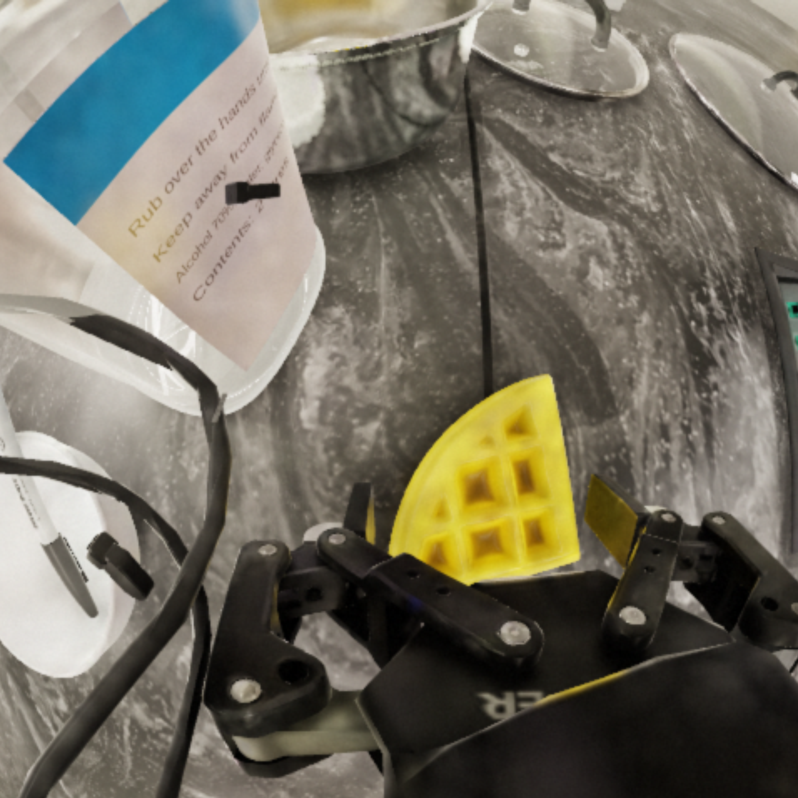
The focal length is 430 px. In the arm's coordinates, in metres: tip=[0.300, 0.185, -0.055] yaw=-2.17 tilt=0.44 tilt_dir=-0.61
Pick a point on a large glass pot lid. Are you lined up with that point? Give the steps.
Large glass pot lid: pixel (788, 157)
Where the gripper would land: (475, 486)
Gap right in the picture ~ 0.316 m
Gap up in the picture ~ 0.262 m
Picture right, in the arm's axes = (cos(yaw), sin(yaw)) = (cos(-2.17), sin(-2.17)) = (-0.564, -0.826)
Picture up, in the arm's axes = (-sin(yaw), cos(yaw)) = (0.826, -0.564)
Move = gap right * picture right + gap up * picture up = 0.316 * (-0.564, -0.826) + 0.262 * (0.826, -0.564) = (0.038, -0.409) m
New position = tip + move = (0.300, 0.185) + (0.038, -0.409) = (0.338, -0.224) m
Length of the move = sqrt(0.038**2 + (-0.409)**2) = 0.411 m
Lined up (within 0.02 m)? 0.411 >= 0.02, so no
